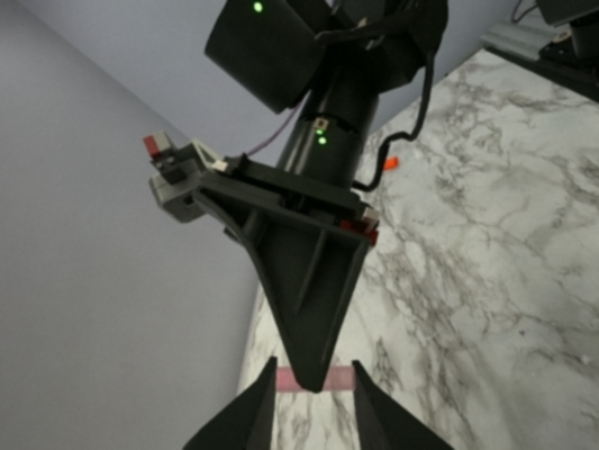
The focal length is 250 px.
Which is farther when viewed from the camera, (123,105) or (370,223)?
(123,105)

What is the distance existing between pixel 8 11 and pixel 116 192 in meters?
0.452

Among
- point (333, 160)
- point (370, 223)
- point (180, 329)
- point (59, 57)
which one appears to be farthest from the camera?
point (59, 57)

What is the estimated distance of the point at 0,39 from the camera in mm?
524

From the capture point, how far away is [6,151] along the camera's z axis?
0.445 m

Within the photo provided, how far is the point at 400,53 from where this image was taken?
166mm

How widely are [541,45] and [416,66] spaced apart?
491mm

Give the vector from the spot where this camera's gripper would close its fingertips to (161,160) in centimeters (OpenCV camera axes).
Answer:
(-10.2, -13.4, 2.2)

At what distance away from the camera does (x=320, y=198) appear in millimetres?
136

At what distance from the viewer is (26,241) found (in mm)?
409

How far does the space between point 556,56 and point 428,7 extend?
42.6 centimetres

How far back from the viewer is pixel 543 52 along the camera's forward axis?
0.415 metres

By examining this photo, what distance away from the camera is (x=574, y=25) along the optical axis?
327mm

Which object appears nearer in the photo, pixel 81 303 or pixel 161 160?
pixel 161 160

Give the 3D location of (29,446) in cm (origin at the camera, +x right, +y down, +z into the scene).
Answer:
(-32.9, 27.0, 32.2)

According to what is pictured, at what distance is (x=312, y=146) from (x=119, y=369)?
482 millimetres

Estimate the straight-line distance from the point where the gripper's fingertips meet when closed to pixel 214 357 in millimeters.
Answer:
465

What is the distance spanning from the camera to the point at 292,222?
0.138m

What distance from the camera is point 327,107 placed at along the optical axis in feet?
0.559

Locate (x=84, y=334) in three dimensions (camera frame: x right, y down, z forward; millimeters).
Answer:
(-332, 171, 406)

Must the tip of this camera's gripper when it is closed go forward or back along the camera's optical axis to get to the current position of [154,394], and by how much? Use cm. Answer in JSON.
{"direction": "forward", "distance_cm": 28.4}

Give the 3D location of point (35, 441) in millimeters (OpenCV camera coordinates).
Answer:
(-327, 269, 327)

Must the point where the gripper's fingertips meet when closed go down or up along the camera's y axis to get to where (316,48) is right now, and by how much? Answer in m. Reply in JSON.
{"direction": "up", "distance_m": 0.202}

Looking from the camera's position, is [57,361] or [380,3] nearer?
[380,3]

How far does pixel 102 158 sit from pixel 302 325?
63.6cm

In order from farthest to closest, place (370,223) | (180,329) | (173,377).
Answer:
(180,329) > (173,377) > (370,223)

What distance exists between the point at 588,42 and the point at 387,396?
525 mm
